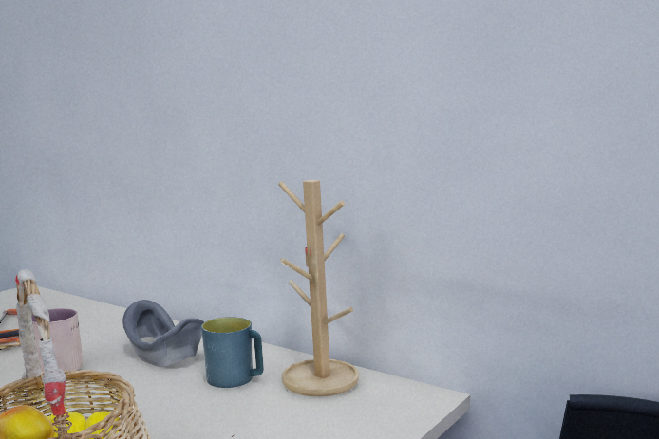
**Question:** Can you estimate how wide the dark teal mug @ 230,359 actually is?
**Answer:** 9.2 cm

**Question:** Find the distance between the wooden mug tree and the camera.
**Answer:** 107.7 cm

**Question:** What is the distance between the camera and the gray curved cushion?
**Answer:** 112.8 cm

